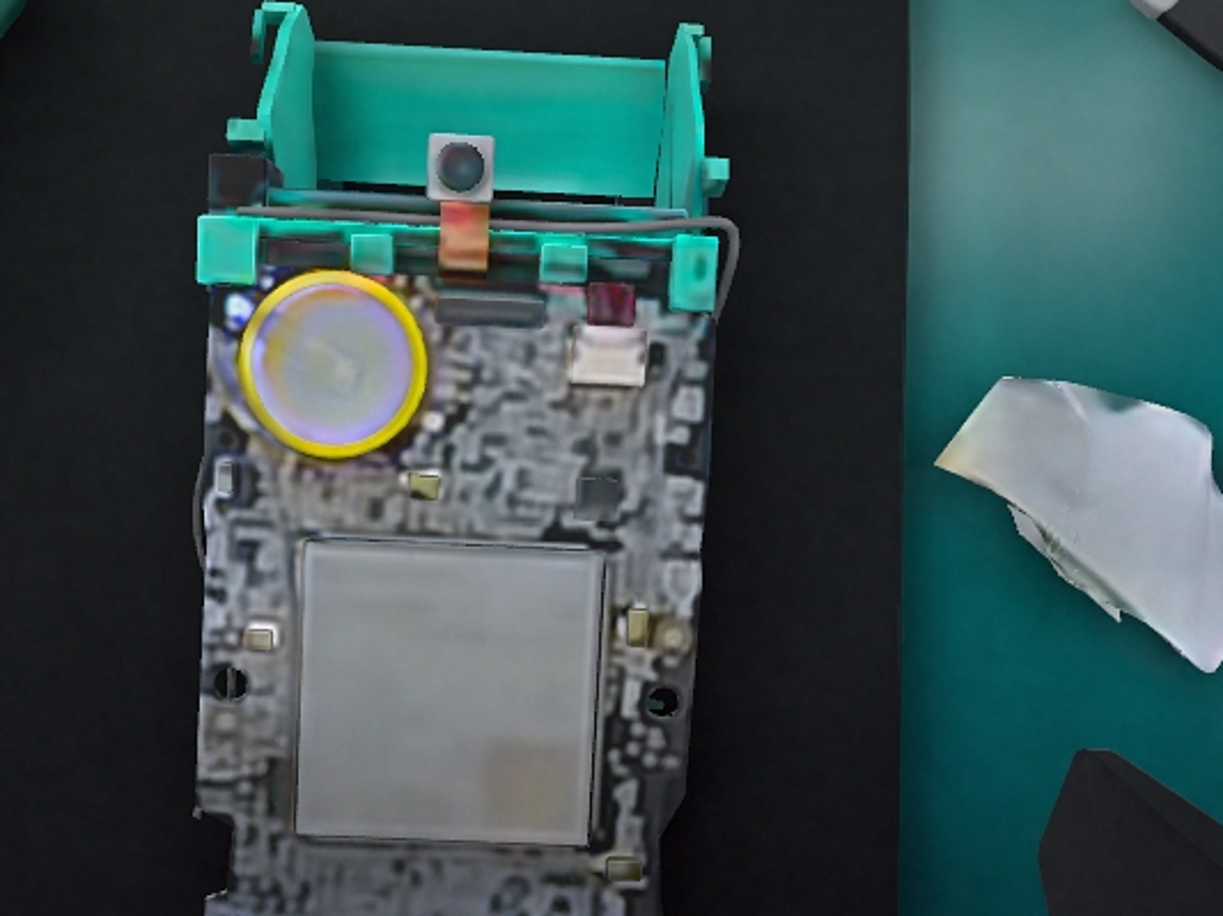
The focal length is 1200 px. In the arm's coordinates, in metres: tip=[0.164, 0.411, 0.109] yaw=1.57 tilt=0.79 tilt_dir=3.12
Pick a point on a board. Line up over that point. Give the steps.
Board: pixel (382, 462)
Spot straight below the gripper: (500, 758)
Offset right in the picture ≈ -0.019 m
Offset up in the picture ≈ 0.038 m
Picture right, in the arm's axes = (cos(yaw), sin(yaw)) = (cos(1.57), sin(1.57)) = (0.001, 1.000)
Picture up, in the arm's axes = (-sin(yaw), cos(yaw)) = (-1.000, 0.001)
Move = offset right × picture right + offset up × picture up = -0.019 × (0.001, 1.000) + 0.038 × (-1.000, 0.001) = (-0.038, -0.019) m
Target = tip + move = (0.164, 0.411) + (-0.038, -0.019) = (0.126, 0.392) m
Length of the move = √((-0.038)² + (-0.019)²) = 0.042 m
Lined up before moving (within 0.02 m)? 0.042 ≥ 0.02, so no
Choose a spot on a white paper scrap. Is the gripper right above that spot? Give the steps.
White paper scrap: pixel (1187, 579)
Spot straight below the gripper: (500, 758)
Offset right in the picture ≈ 0.115 m
Offset up in the picture ≈ 0.037 m
Picture right, in the arm's axes = (cos(yaw), sin(yaw)) = (cos(1.57), sin(1.57)) = (0.001, 1.000)
Picture up, in the arm's axes = (-sin(yaw), cos(yaw)) = (-1.000, 0.001)
Move = offset right × picture right + offset up × picture up = 0.115 × (0.001, 1.000) + 0.037 × (-1.000, 0.001) = (-0.037, 0.115) m
Target = tip + move = (0.164, 0.411) + (-0.037, 0.115) = (0.127, 0.526) m
Length of the move = √((-0.037)² + 0.115²) = 0.121 m
Lined up (within 0.02 m)? 0.121 ≥ 0.02, so no
